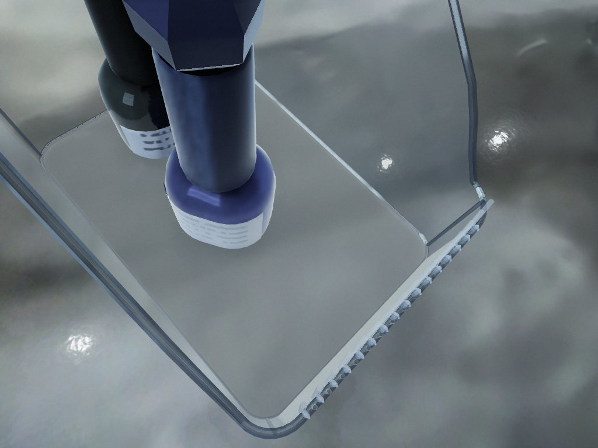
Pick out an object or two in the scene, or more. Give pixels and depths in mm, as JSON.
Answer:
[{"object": "blue small bottle", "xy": [226, 223], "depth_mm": 109}]

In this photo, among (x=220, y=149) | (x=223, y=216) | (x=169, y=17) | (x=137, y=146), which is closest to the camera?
(x=169, y=17)

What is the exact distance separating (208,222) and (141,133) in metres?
0.042

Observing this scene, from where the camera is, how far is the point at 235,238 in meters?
0.119

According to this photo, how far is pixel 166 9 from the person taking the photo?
0.177ft

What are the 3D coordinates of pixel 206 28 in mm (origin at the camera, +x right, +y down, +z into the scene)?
(-14, -29, 56)

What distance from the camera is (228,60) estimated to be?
0.206ft

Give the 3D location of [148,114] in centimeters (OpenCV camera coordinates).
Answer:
(-4.7, -3.4, 11.8)

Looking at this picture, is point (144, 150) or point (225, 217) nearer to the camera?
point (225, 217)

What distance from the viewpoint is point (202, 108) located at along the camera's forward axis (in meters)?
0.072

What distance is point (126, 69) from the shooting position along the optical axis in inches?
4.22

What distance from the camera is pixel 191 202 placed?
0.104 meters

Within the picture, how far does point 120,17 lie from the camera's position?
0.092 meters

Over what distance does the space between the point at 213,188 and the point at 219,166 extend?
11 millimetres

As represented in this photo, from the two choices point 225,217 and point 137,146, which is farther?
point 137,146

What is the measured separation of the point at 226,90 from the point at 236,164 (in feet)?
0.082

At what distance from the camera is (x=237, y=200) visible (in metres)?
0.104
